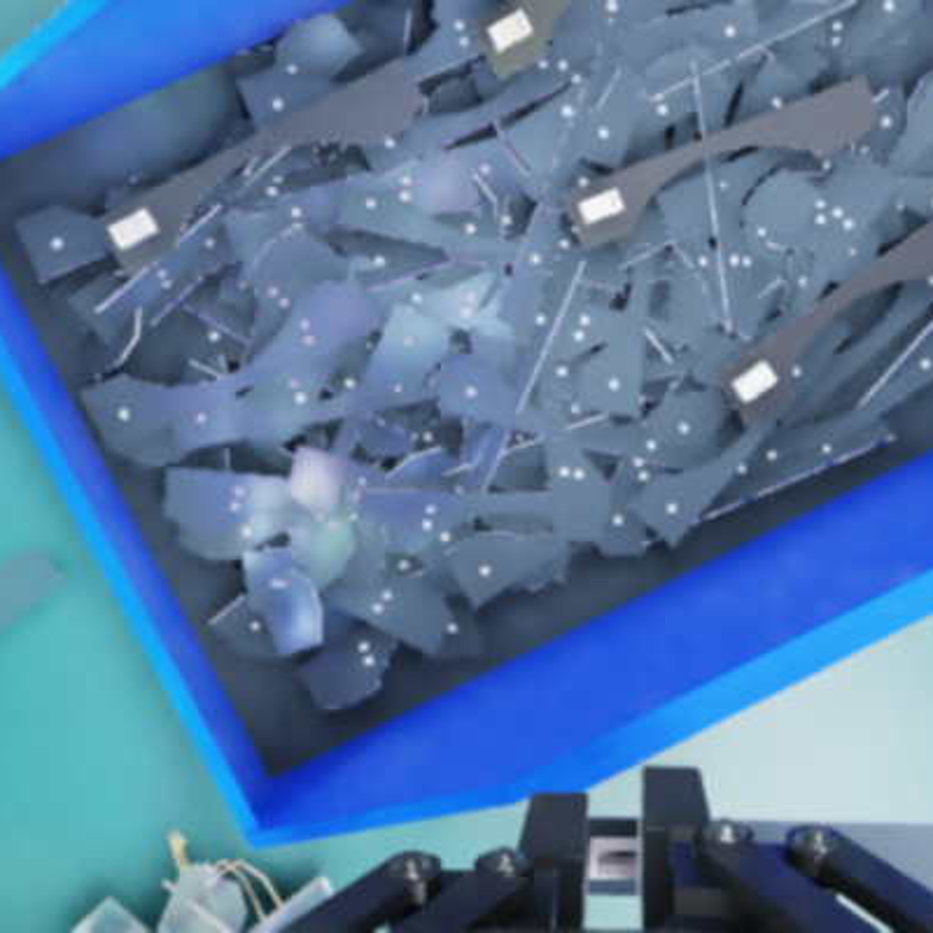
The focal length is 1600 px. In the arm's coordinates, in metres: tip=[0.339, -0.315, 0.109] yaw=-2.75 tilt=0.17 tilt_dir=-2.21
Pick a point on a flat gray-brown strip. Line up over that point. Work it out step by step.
Flat gray-brown strip: at (626, 192)
Where the gripper would land: (536, 653)
Gap right in the image ≈ 0.013 m
Gap up in the image ≈ 0.089 m
Image right, in the arm's axes = (cos(yaw), sin(yaw)) = (cos(-2.75), sin(-2.75)) = (-0.924, -0.382)
Image up, in the arm's axes = (-sin(yaw), cos(yaw)) = (0.382, -0.924)
Move = gap right × image right + gap up × image up = 0.013 × (-0.924, -0.382) + 0.089 × (0.382, -0.924) = (0.022, -0.087) m
Target = tip + move = (0.339, -0.315) + (0.022, -0.087) = (0.361, -0.402) m
Distance to move = √(0.022² + (-0.087)²) = 0.090 m
Lined up already (within 0.02 m)? 0.090 ≥ 0.02, so no
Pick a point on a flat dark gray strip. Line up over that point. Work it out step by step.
Flat dark gray strip: at (12, 591)
Where the gripper would land: (536, 653)
Gap right in the image ≈ -0.098 m
Gap up in the image ≈ 0.016 m
Image right, in the arm's axes = (cos(yaw), sin(yaw)) = (cos(-2.75), sin(-2.75)) = (-0.924, -0.382)
Image up, in the arm's axes = (-sin(yaw), cos(yaw)) = (0.382, -0.924)
Move = gap right × image right + gap up × image up = -0.098 × (-0.924, -0.382) + 0.016 × (0.382, -0.924) = (0.097, 0.023) m
Target = tip + move = (0.339, -0.315) + (0.097, 0.023) = (0.436, -0.292) m
Distance to move = √(0.097² + 0.023²) = 0.100 m
Lined up already (within 0.02 m)? 0.100 ≥ 0.02, so no
